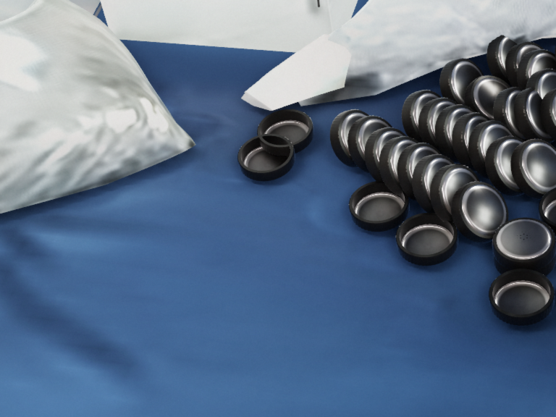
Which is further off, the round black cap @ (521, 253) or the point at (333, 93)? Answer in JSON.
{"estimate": "point at (333, 93)"}
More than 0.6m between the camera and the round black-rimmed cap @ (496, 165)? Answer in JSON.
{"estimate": true}
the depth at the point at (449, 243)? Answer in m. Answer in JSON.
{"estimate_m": 1.4}
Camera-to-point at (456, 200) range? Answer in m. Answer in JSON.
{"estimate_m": 1.4}
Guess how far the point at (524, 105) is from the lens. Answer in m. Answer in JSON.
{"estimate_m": 1.4}
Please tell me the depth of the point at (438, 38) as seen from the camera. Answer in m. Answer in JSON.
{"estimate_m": 1.5}
